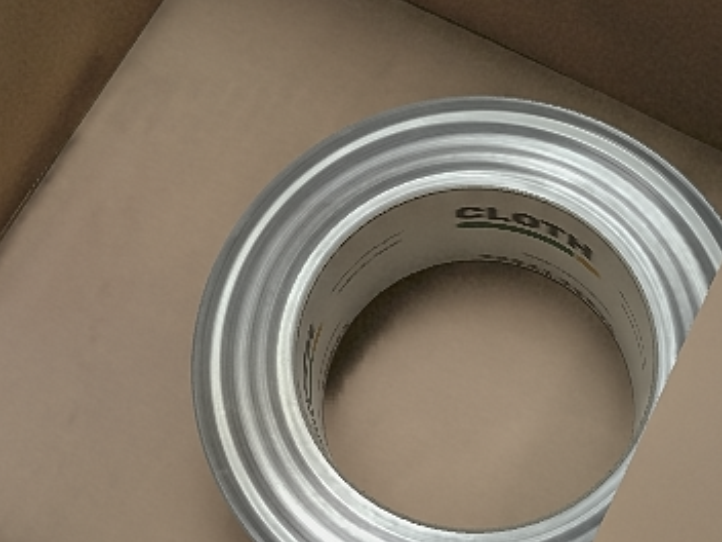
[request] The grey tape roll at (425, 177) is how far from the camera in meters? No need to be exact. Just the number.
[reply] 0.33
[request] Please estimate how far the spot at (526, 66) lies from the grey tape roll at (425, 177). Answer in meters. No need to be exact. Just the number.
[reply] 0.08
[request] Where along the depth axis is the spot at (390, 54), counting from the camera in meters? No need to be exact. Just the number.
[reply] 0.40
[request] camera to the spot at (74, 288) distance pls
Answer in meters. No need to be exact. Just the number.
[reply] 0.39
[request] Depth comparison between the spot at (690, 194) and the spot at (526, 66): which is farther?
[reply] spot at (526, 66)
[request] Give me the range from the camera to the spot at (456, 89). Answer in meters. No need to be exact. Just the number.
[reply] 0.40
